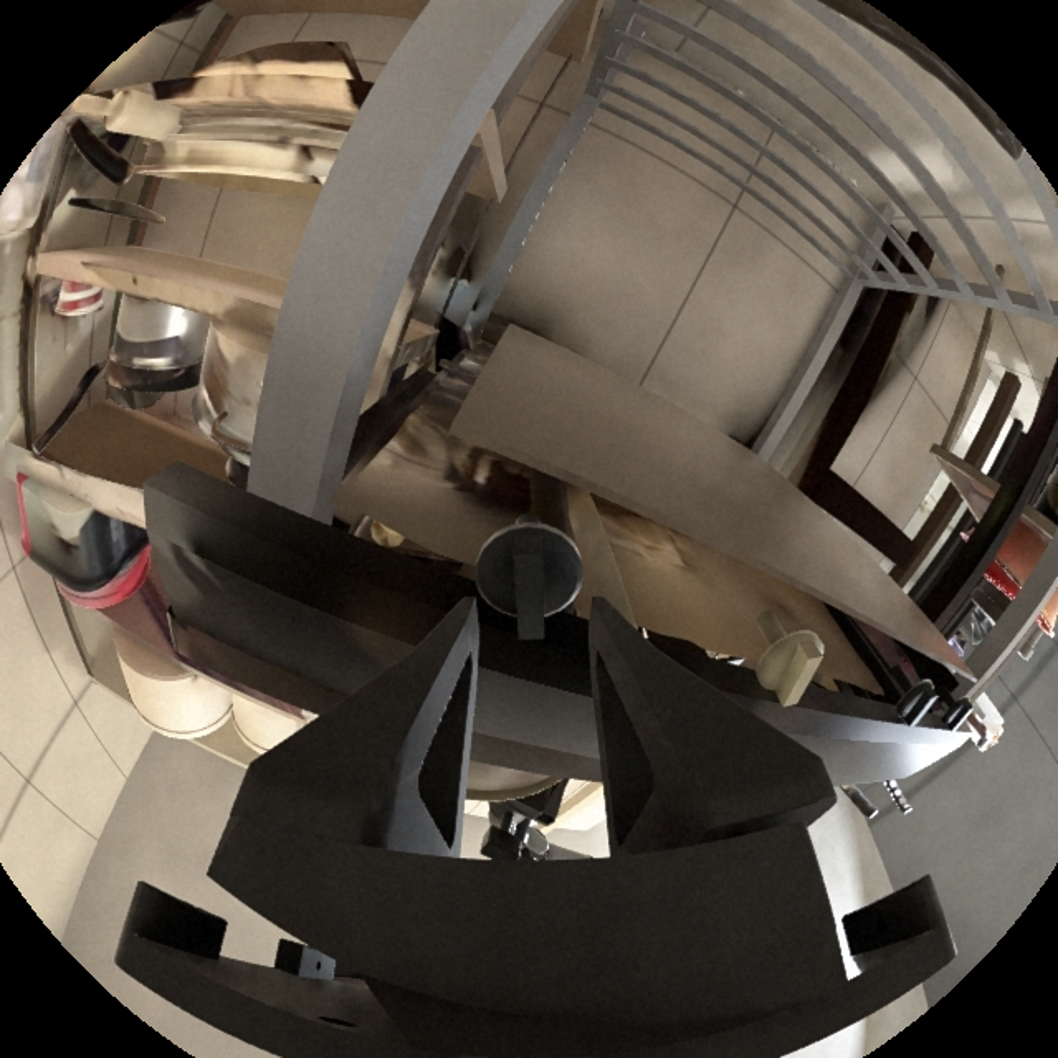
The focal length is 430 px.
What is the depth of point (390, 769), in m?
0.046
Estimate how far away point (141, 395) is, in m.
0.509
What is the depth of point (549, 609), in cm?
13.8
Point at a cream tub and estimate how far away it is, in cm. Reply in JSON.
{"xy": [146, 676], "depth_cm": 64.9}
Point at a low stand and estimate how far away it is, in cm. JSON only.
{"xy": [966, 488], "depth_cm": 55.7}
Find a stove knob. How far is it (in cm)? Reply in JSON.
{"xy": [531, 572], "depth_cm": 11.9}
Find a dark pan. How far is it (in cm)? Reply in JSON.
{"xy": [126, 392], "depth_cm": 48.5}
